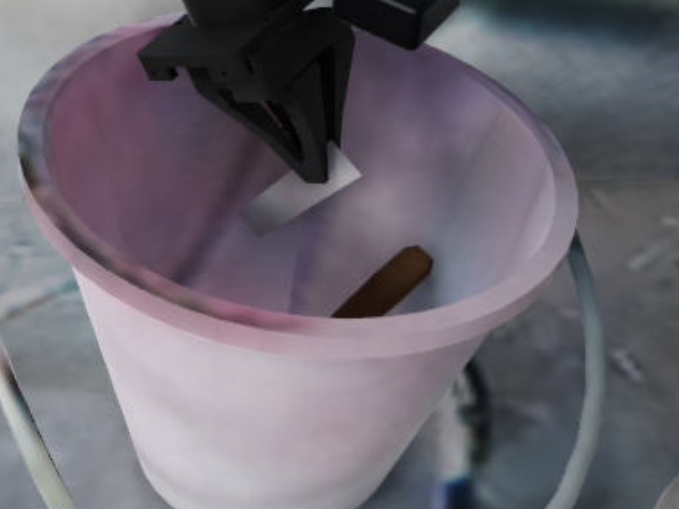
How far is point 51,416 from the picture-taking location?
660 mm

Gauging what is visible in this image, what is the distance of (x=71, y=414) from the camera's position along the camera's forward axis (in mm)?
661

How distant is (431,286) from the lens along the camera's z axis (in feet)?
2.084

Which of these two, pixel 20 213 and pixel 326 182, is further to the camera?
pixel 20 213

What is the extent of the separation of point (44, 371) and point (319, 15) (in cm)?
30.4

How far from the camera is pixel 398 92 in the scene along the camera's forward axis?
24.78 inches

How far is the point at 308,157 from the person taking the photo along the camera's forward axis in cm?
55.2

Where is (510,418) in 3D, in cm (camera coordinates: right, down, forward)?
(10.2, 9.7, 66.3)

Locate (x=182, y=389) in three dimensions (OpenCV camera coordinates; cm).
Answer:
(-6.9, 6.0, 49.6)

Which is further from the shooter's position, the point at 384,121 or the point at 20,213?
the point at 20,213

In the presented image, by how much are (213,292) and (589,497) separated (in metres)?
0.253

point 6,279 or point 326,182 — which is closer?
point 326,182

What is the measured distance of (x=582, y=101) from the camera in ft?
2.643

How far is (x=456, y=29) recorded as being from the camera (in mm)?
760

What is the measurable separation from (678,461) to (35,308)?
411 mm

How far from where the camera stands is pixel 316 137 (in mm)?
536

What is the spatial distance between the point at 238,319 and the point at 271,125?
155mm

